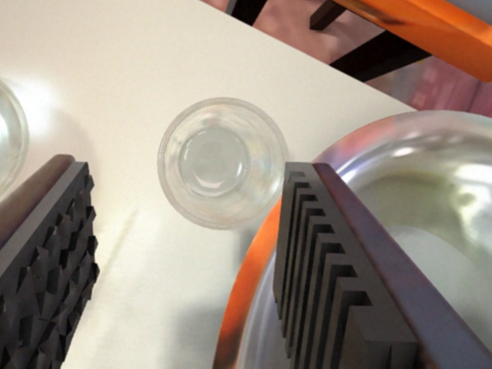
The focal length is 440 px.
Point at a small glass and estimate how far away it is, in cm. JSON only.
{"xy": [223, 163], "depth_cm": 20.5}
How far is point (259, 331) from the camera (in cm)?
20.5
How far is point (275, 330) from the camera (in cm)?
21.5
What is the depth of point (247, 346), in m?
0.193
